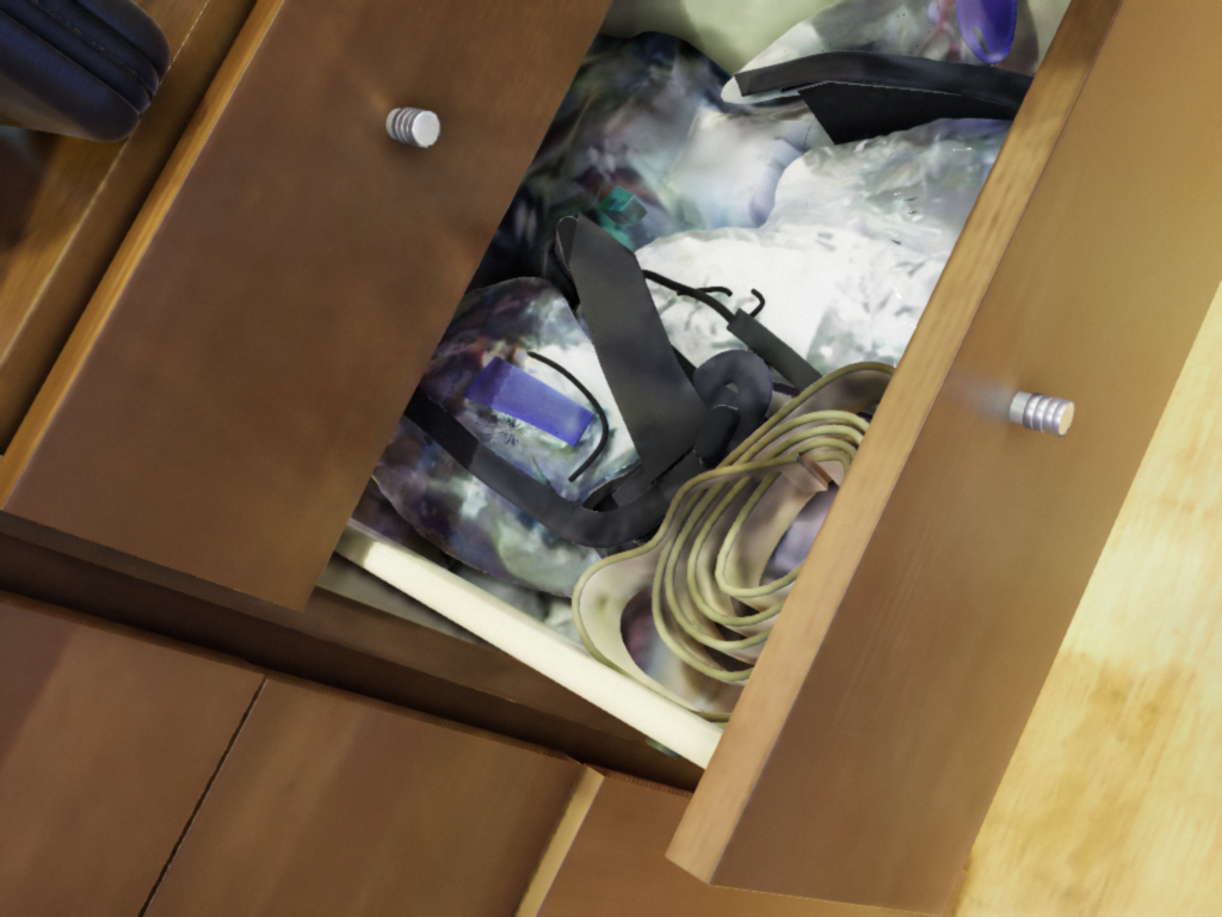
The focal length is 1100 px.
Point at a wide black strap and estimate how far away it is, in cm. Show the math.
Pixel: (646, 371)
Edges: (596, 355), (664, 327)
Apparent size = √((664 − 596)² + (355 − 327)²) = 74 px
True size ≈ 2.9 cm
Depth = focal length × true size / apparent size = 1100 × 2.9 / 74 = 43.1 cm
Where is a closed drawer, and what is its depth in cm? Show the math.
Pixel: (214, 463)
Edges: (157, 179), (447, 326)
Apparent size = √((447 − 157)² + (326 − 179)²) = 325 px
True size ≈ 12.1 cm
Depth = focal length × true size / apparent size = 1100 × 12.1 / 325 = 41.0 cm
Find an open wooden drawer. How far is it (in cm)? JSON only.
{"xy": [889, 598], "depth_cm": 33.1}
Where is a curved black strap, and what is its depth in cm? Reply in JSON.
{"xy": [524, 498], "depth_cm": 45.9}
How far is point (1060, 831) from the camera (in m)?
1.120
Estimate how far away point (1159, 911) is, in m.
1.051
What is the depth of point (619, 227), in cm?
51.9
